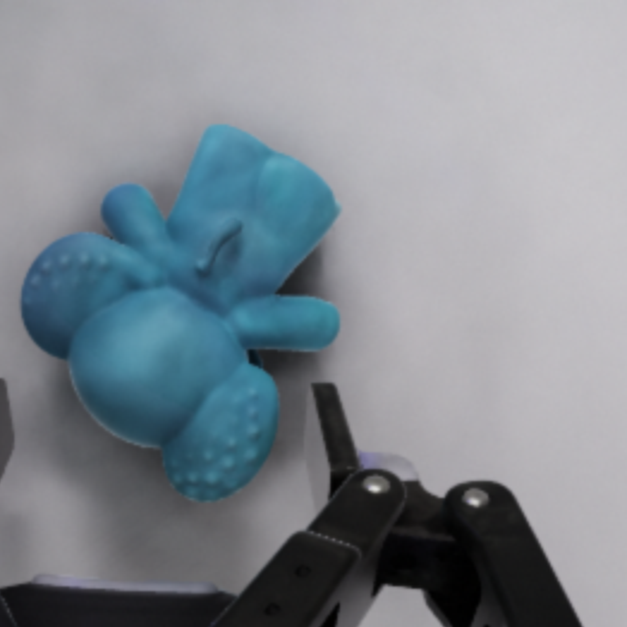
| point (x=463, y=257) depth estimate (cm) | 21.1 |
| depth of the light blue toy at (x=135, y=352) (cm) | 15.3 |
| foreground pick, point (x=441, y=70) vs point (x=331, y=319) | point (x=331, y=319) |
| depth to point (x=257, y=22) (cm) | 19.8 |
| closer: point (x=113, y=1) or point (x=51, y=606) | point (x=51, y=606) |
